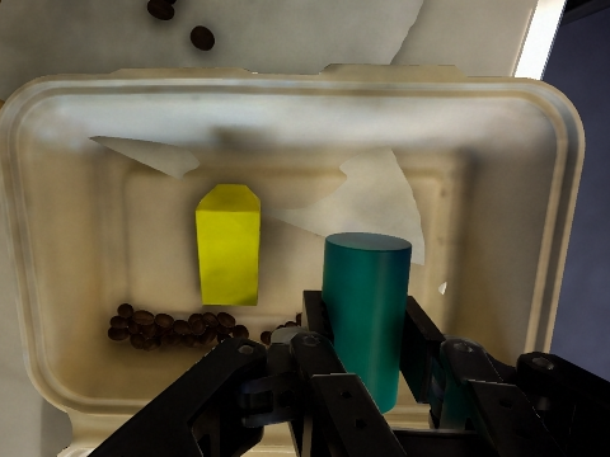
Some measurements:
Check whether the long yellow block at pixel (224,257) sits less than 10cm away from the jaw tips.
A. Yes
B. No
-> A.
